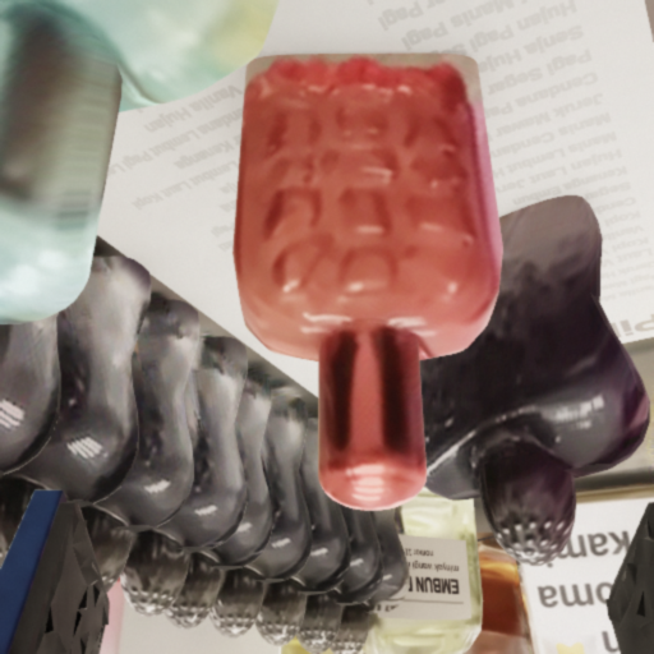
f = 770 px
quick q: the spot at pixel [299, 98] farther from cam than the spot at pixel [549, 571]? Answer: No
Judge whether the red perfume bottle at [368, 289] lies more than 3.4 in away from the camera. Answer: Yes
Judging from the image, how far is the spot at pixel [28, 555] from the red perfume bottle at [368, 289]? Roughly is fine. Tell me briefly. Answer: Around 3 in, point to point.
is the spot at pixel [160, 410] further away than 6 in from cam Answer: Yes
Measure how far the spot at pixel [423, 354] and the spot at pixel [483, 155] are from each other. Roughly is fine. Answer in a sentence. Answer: They're about 2 in apart.
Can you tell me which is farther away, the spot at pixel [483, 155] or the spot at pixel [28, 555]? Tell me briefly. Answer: the spot at pixel [483, 155]
